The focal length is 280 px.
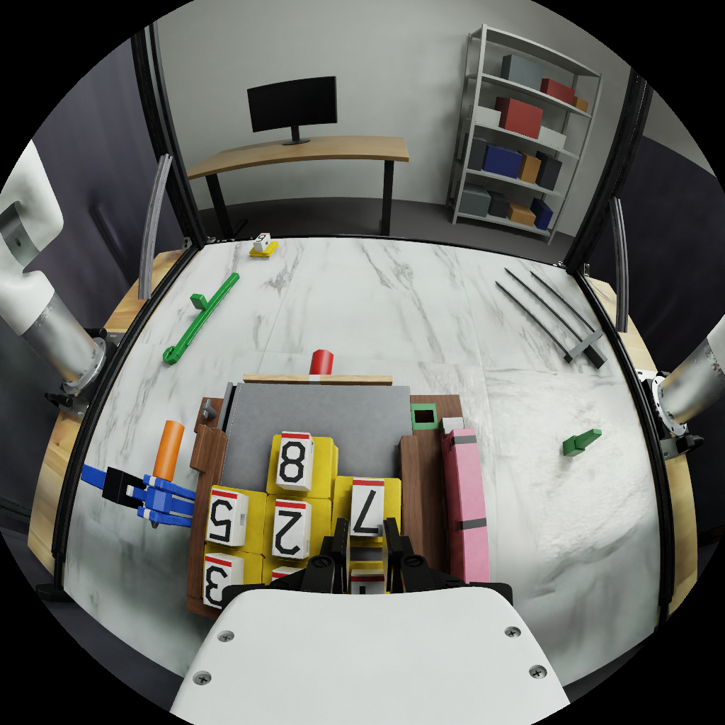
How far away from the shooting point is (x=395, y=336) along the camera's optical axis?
0.384 m

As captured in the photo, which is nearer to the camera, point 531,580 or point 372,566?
point 372,566

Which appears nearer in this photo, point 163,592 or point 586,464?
point 163,592

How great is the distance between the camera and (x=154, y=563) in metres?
0.194

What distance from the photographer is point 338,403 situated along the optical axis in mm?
233

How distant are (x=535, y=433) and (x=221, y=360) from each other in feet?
1.435

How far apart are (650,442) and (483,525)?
411 mm

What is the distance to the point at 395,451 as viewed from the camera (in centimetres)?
20.9

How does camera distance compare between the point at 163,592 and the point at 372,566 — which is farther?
the point at 163,592

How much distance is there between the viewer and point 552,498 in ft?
0.811

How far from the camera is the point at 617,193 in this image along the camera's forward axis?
0.308m

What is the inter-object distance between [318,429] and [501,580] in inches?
10.01

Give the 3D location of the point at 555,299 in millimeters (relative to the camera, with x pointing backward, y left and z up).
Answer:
(-448, -387, 127)

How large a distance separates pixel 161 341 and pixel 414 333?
0.417 m

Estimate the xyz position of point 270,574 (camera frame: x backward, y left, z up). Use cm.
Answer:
(-14.2, 6.3, -14.5)

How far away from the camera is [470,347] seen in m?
0.374

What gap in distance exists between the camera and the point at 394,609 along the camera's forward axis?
2.48 inches
